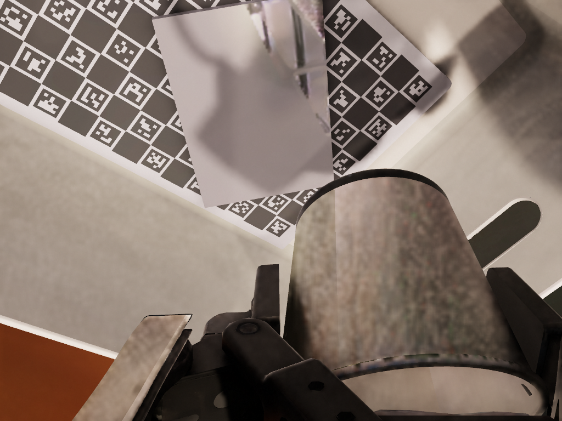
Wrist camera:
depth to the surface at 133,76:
33.3 cm
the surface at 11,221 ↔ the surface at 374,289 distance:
23.3 cm
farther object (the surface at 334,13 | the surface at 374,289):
The surface at 334,13
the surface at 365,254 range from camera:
13.3 cm
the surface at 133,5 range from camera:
30.6 cm
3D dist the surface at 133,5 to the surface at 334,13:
12.5 cm
